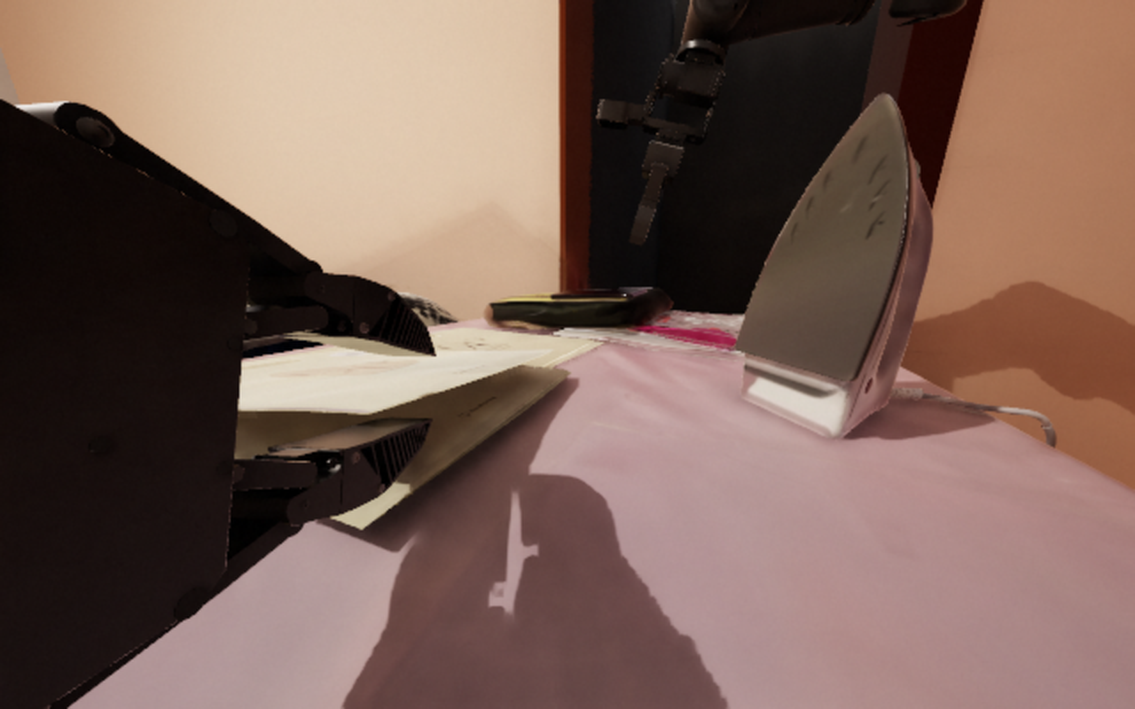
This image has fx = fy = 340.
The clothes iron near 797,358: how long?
Around 24.1cm, longest side.
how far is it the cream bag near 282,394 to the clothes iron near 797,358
About 36.6cm apart.
